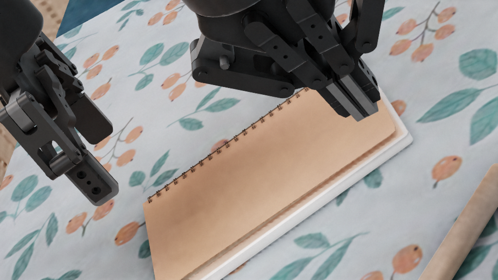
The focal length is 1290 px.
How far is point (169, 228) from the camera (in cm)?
97.8
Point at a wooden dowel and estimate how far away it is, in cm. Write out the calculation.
Location: (486, 204)
Edge pixels: (456, 220), (479, 235)
Size in pixels = √((479 - 456)² + (235 - 220)²) = 27 px
True size ≈ 1.6 cm
Distance = focal length · true size / size in pixels = 1290 · 1.6 / 27 = 76.4 cm
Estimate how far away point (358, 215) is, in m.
0.865
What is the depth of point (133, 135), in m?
1.160
